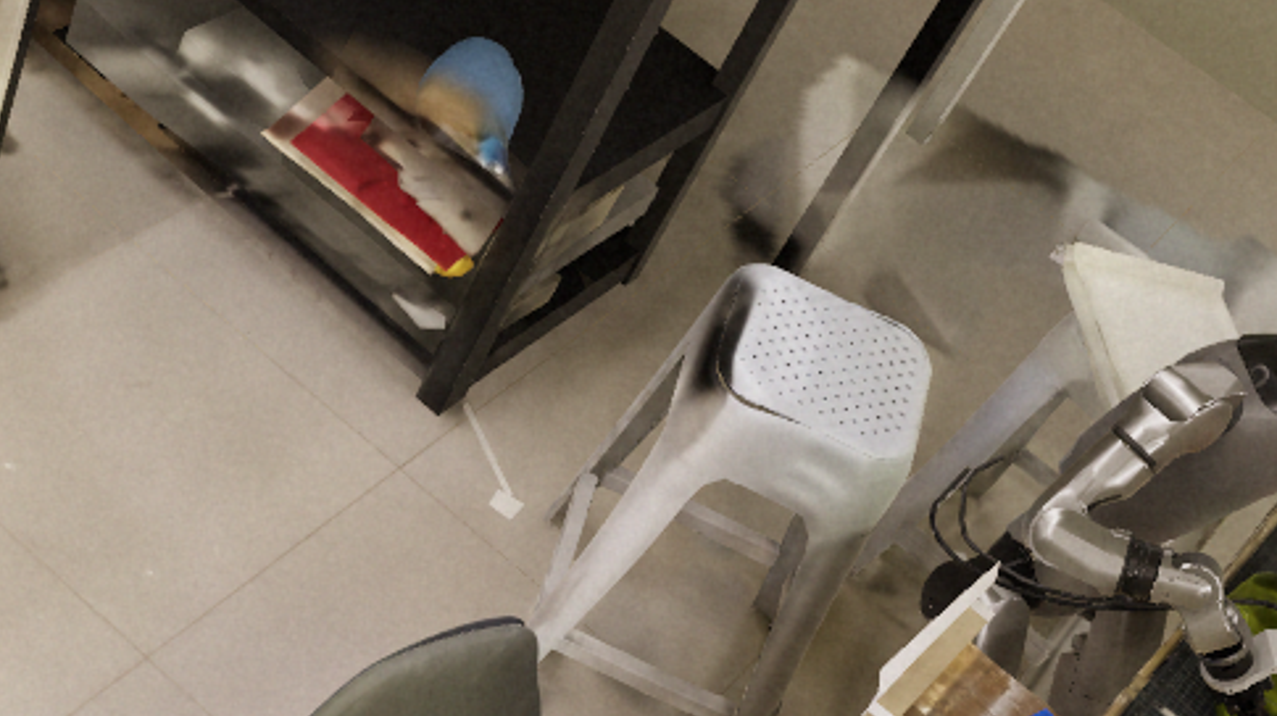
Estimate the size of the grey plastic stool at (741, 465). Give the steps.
Actual span ≈ 60.8 cm
Edge pixels: (624, 683), (834, 295)
Span in pixels = √((834 − 624)² + (683 − 295)²) = 441 px
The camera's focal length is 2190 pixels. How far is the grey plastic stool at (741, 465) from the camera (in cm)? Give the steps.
Depth = focal length × actual span ÷ span in pixels = 2190 × 60.8 ÷ 441 = 301.9 cm
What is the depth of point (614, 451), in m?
3.306
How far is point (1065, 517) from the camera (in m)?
2.277
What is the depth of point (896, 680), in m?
2.248
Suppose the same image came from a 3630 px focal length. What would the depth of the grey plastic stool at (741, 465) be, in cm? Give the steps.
Depth = focal length × actual span ÷ span in pixels = 3630 × 60.8 ÷ 441 = 500.5 cm
